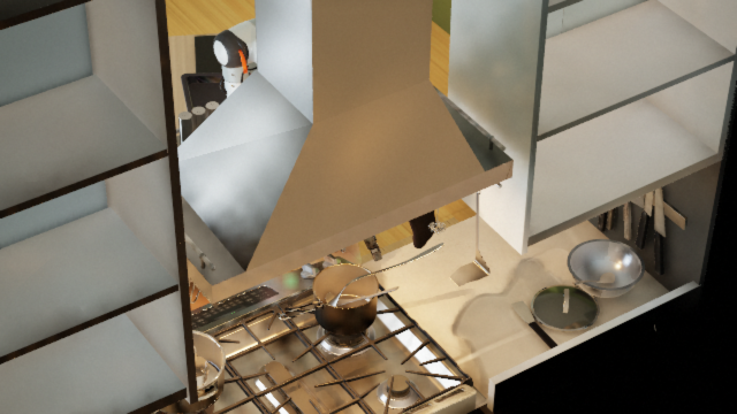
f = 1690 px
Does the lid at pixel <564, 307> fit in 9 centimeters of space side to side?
nope
